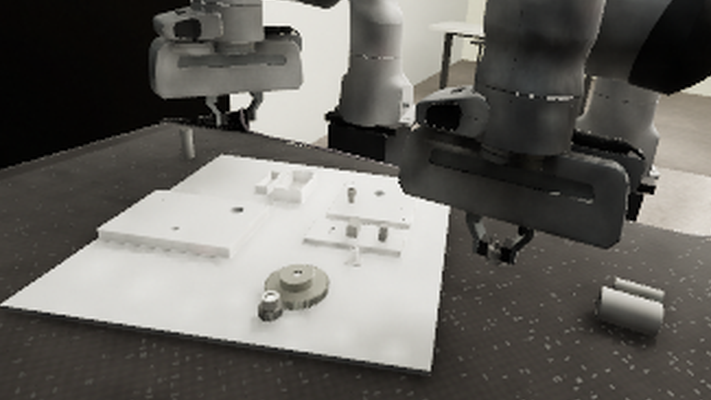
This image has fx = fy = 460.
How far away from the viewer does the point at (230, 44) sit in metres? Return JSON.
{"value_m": 0.624}
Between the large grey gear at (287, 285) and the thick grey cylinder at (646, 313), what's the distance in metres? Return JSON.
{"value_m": 0.350}
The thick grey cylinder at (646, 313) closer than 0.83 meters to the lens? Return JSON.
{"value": true}
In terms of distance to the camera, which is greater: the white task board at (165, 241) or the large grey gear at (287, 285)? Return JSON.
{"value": "white task board"}
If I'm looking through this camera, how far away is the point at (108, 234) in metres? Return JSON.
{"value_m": 0.553}
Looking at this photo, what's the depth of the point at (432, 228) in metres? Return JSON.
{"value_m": 0.596}
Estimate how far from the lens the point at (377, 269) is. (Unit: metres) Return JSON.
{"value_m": 0.513}
